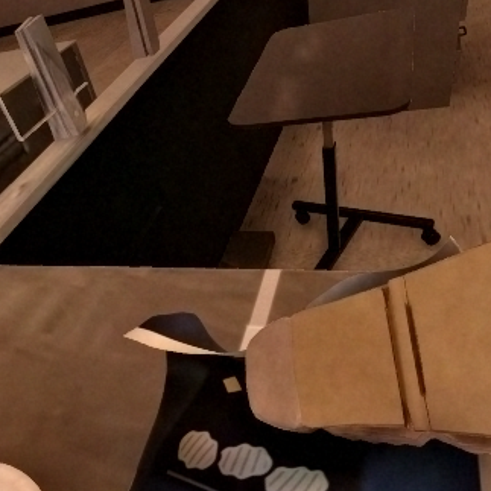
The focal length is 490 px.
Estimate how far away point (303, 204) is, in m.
1.824
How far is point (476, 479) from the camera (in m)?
0.120
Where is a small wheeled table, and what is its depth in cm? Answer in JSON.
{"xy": [291, 84], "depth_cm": 121.2}
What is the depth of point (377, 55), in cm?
119.7
